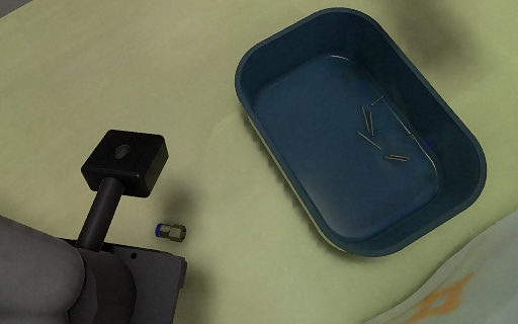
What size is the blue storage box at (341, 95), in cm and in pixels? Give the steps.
Physical size: about 24.6 cm
Endpoints: (295, 22), (427, 233)
Apparent size = sqrt((427 - 295)^2 + (233 - 22)^2) = 249 px
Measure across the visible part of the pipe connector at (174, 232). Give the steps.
Physical size: about 3.2 cm
Endpoints: (155, 229), (186, 234)
Apparent size = sqrt((186 - 155)^2 + (234 - 229)^2) = 31 px
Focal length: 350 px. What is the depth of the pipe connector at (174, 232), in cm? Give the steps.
Distance = focal length * physical size / apparent size = 350 * 3.2 / 31 = 36.1 cm
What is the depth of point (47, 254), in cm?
15.0
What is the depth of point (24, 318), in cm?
14.3
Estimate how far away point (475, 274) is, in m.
0.249
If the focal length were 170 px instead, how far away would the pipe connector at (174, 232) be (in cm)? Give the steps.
Distance = focal length * physical size / apparent size = 170 * 3.2 / 31 = 17.5 cm
